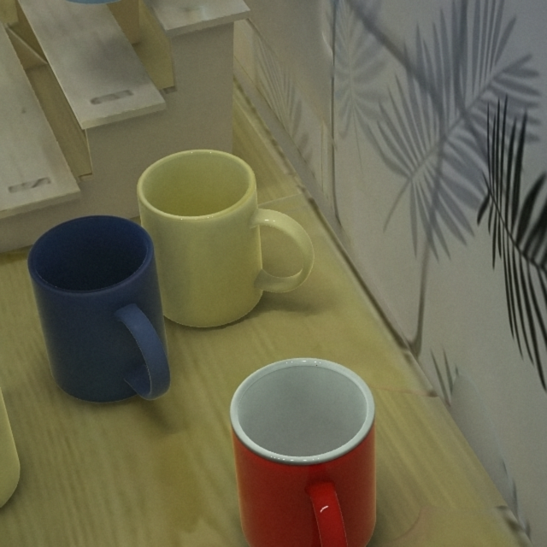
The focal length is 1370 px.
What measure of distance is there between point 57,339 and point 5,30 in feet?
1.344

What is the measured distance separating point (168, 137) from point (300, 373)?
0.973ft

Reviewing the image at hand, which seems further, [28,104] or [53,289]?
[28,104]

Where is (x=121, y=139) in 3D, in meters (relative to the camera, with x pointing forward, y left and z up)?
(1.001, 0.111, 0.098)

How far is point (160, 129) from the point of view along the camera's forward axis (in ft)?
3.307

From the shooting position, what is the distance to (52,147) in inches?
40.76

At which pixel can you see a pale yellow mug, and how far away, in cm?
(192, 241), 89.5 cm

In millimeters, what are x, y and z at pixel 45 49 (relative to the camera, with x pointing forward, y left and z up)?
(1036, 173, 170)

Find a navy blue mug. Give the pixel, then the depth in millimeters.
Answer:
[96, 292], 833 millimeters

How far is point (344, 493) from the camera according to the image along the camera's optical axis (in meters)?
0.744

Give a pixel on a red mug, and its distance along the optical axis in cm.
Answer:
(304,499), 73.8 cm

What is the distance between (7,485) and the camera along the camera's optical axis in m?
0.827

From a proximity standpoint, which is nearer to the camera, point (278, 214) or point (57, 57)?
point (278, 214)

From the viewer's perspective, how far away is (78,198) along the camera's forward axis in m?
1.019

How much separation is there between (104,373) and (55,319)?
0.050 metres

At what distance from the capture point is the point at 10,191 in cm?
99.5

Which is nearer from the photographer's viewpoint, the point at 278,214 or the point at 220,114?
the point at 278,214

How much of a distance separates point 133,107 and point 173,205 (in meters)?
0.076

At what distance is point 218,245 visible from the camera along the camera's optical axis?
0.900 m

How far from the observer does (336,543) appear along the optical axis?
2.335ft
